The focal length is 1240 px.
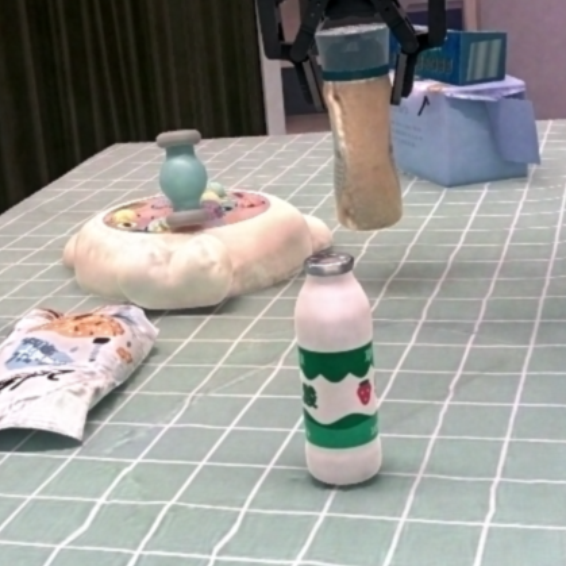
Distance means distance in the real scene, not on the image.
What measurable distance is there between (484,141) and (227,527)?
0.711 metres

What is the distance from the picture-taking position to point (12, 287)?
1.017 m

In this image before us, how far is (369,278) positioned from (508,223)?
7.21 inches

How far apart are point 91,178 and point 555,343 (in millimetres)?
762

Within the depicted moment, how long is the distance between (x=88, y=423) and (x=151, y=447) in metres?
0.059

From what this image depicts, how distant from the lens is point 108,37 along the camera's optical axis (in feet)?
5.549

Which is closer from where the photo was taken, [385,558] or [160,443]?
[385,558]

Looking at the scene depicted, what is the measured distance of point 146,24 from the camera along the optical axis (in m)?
1.719

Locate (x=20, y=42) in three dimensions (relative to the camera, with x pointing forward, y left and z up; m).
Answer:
(1.626, 0.348, 0.319)

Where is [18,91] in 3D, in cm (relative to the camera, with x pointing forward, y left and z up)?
(163.7, 35.3, 25.6)

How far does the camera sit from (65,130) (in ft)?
5.530

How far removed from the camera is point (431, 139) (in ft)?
4.031

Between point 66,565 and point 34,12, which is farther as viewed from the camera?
point 34,12

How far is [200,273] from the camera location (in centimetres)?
88.8

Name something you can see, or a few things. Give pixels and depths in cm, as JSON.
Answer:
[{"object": "beige sauce bottle", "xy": [378, 208], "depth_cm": 89.3}, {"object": "small white drink bottle", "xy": [335, 301], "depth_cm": 59.1}, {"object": "white toy", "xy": [195, 254], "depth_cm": 88.9}, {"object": "teal toy hammer", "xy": [183, 173], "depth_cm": 93.6}]

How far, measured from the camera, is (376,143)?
88.3cm

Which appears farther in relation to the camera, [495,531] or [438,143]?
[438,143]

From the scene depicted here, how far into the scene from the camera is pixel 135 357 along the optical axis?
798 mm
